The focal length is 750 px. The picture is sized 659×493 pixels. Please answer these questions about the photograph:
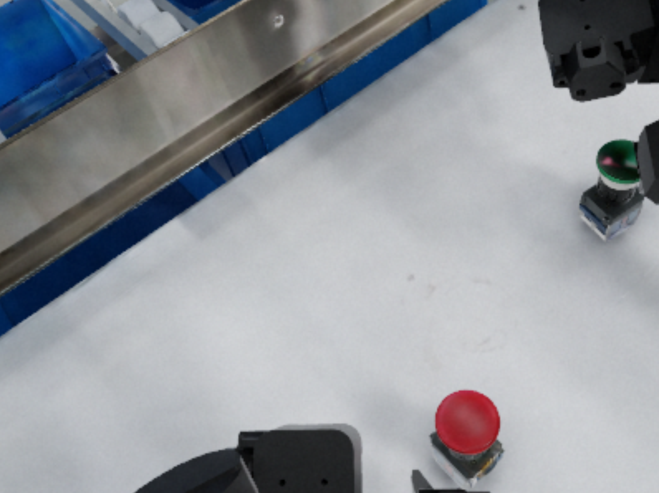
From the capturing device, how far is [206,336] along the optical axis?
0.592 metres

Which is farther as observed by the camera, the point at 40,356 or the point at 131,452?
the point at 40,356

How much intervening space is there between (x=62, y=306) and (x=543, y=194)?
40.5 cm

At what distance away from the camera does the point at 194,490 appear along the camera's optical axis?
0.288m

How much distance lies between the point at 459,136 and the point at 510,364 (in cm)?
22.0

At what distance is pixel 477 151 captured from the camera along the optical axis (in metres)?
0.649

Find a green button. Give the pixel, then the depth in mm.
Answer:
[611,196], 544 mm

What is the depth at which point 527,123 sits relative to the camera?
2.158ft

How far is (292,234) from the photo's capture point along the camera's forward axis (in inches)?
24.85

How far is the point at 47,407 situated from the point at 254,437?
0.902 ft

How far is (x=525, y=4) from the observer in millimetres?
738

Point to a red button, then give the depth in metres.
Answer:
(462, 435), 0.439 metres

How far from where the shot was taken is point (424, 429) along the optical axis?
52.9cm

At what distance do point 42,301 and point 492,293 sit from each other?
844mm

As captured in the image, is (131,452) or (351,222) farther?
(351,222)

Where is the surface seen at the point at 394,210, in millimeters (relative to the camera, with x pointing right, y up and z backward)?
(56, 30, -629)

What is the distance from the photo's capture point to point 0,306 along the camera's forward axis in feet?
3.939

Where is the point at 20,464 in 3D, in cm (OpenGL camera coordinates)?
(-21.9, -15.5, -56.0)
